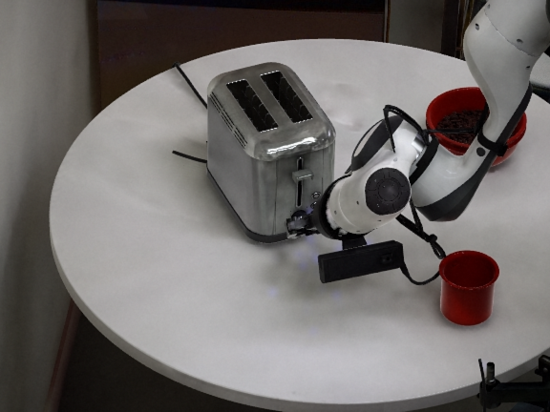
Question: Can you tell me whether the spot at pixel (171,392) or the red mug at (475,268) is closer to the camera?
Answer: red mug at (475,268)

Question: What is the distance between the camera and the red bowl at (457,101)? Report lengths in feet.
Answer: 15.6

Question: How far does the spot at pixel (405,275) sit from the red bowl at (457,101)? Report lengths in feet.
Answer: 1.6

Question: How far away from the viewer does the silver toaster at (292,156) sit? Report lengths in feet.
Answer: 14.5

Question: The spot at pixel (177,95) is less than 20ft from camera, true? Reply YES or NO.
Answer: YES

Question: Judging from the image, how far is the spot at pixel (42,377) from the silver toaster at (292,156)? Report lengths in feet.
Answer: 3.1

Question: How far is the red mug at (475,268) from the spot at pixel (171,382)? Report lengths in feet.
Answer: 3.7

